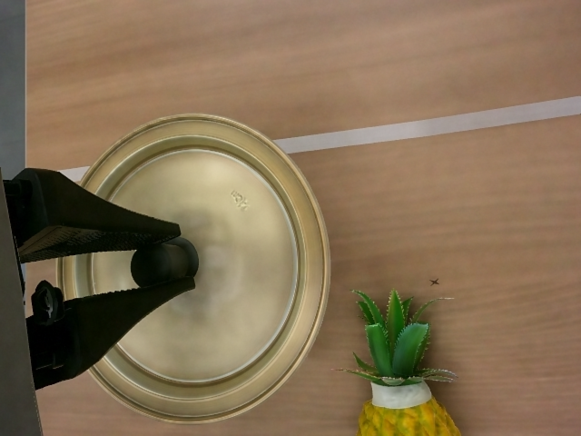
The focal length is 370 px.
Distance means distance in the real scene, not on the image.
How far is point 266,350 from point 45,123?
11.23 inches

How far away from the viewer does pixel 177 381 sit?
208mm

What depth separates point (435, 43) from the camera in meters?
0.256

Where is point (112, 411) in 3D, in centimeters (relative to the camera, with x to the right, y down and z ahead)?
(-14.1, 15.3, 29.2)

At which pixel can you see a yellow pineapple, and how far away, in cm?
(380,416), 20.8 cm

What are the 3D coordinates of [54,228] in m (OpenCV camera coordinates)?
(-0.080, 0.004, 0.126)

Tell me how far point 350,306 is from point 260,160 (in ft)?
0.407

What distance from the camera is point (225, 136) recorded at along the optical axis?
20.2cm

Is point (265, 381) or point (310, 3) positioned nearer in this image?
point (265, 381)

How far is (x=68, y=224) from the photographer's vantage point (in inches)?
5.09

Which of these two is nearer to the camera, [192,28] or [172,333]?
[172,333]

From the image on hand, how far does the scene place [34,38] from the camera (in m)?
0.335

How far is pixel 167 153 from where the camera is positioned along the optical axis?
0.220 m

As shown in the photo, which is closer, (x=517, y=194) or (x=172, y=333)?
(x=172, y=333)

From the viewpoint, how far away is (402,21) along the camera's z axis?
0.262 m

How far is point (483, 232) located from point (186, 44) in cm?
26.4

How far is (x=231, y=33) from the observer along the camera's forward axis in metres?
0.291

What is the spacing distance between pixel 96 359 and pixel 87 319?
0.013m
